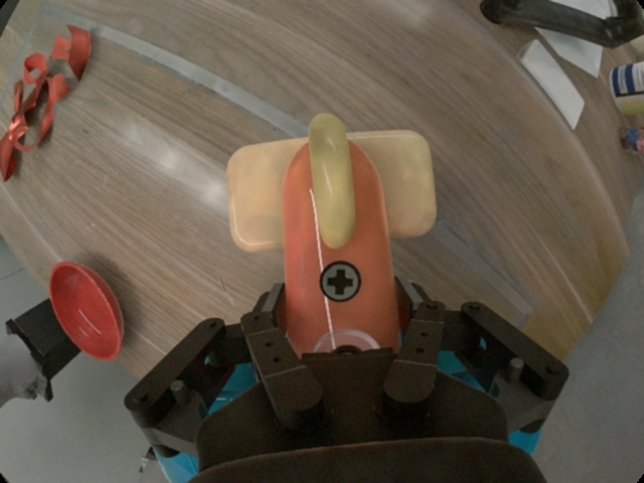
Question: Camera distance of pixel 556,303?
Answer: Roughly 322 mm.

Question: Pick the farther one: pixel 471,71 or the red bowl at 95,306.
Answer: The red bowl at 95,306 sits farther back.

Question: Based on this photo, what's the distance between the toy airplane at 373,191 and the red bowl at 95,306?
Answer: They're about 448 mm apart.

Question: Which would the camera see as farther away: the toy airplane at 373,191 or the red ribbon at 54,91?
Answer: The more distant is the red ribbon.

